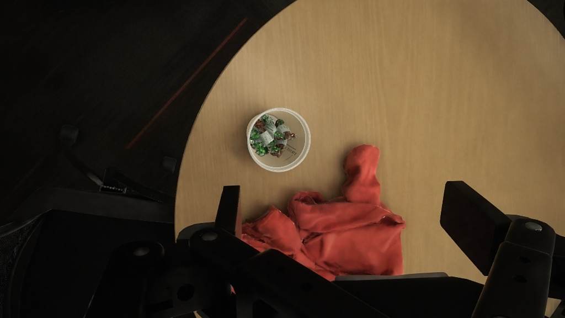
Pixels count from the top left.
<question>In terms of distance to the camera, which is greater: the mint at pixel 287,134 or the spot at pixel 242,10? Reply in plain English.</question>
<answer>It's the spot at pixel 242,10.</answer>
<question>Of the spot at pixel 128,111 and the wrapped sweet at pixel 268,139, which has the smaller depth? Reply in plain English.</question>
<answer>Going with the wrapped sweet at pixel 268,139.</answer>
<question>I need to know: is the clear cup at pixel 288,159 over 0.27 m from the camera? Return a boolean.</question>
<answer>true</answer>
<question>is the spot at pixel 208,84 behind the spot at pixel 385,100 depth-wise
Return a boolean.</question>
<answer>true</answer>
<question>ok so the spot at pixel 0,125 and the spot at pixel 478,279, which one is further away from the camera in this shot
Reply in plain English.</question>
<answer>The spot at pixel 0,125, it's more distant.</answer>
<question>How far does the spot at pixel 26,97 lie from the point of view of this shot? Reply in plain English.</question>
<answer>The camera is 1.198 m from the spot at pixel 26,97.</answer>
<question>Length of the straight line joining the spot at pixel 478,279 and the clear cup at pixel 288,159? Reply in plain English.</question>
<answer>0.528 m or so.</answer>
